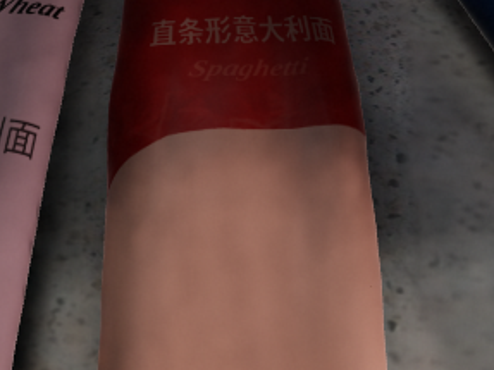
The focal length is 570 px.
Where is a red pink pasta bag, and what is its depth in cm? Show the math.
Location: (272, 190)
Opposite edges: (100, 306), (382, 306)
Size in pixels = 382 − 100 = 282 px
True size ≈ 7.3 cm
Distance from the camera = focal length × true size ÷ size in pixels = 570 × 7.3 ÷ 282 = 14.8 cm
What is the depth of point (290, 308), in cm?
14.1
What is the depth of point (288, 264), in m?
0.15
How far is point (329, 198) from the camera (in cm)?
15.3
